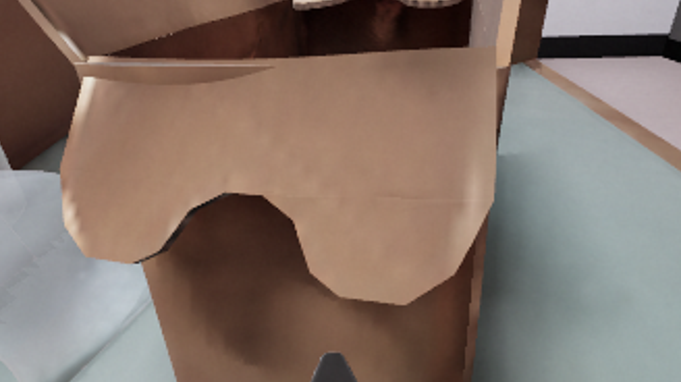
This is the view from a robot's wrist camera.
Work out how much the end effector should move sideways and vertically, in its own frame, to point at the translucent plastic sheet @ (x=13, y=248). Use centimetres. Left: 15 cm, down: 3 cm.
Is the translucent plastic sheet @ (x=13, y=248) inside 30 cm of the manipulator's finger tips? Yes.
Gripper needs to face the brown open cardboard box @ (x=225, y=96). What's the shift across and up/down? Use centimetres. Left: 3 cm, up: 6 cm.
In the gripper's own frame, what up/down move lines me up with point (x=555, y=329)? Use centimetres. Down: 7 cm.
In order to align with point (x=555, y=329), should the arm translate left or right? Right.
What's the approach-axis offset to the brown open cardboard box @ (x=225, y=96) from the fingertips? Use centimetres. About 3 cm.
